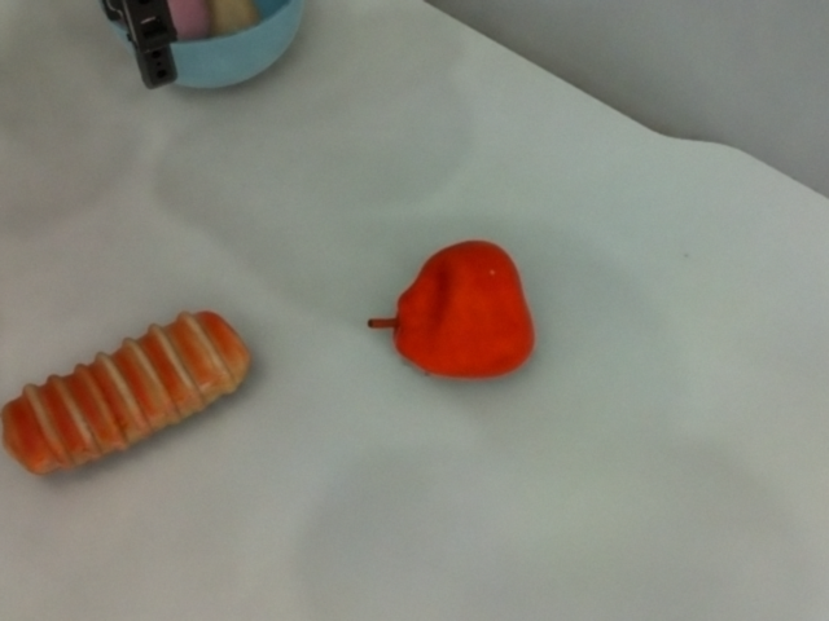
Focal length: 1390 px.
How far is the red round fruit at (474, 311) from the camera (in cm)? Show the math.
True size ≈ 8.1 cm
Edges: (420, 368), (516, 268)
Size in the image = √((516 - 420)² + (368 - 268)²) = 139 px
Distance = focal length × true size / size in the image = 1390 × 8.1 / 139 = 81.0 cm
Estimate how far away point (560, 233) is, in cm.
91.4
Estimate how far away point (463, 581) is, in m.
0.758
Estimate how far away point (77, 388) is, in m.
0.812
